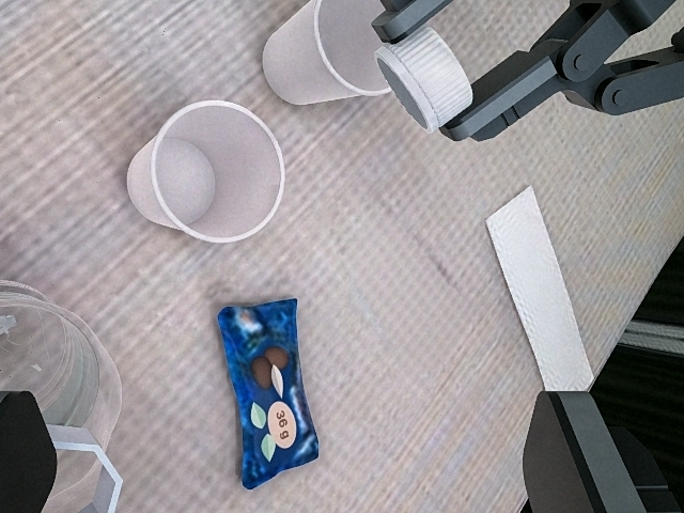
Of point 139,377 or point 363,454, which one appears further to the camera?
point 363,454

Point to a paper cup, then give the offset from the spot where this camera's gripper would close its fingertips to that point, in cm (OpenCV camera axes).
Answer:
(222, 172), offset (-6.1, -7.6, 25.0)

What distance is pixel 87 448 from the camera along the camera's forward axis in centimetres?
12.8

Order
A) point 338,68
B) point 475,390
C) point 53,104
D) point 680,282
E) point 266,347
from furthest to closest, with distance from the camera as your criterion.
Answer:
point 680,282
point 475,390
point 338,68
point 266,347
point 53,104

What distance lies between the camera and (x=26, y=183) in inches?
12.46

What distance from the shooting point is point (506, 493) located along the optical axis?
0.529m

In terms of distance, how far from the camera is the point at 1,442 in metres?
0.088

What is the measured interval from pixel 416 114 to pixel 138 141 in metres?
0.202

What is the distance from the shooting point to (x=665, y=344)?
3.659ft

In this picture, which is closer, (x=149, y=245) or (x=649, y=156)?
(x=149, y=245)

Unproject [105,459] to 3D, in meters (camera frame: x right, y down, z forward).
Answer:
(-0.051, 0.044, 0.130)

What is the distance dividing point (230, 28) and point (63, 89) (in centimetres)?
10.8

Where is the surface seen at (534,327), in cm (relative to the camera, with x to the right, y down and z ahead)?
(17.2, 6.3, 53.5)

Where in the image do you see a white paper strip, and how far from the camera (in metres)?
(546, 336), 0.545 metres

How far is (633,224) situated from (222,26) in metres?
0.462

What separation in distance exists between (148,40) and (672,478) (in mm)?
929

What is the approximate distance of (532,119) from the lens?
53.1 centimetres

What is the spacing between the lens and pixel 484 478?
51.3 centimetres

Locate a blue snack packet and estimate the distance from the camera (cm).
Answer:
(269, 376), 37.8 cm

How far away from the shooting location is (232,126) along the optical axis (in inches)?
12.34
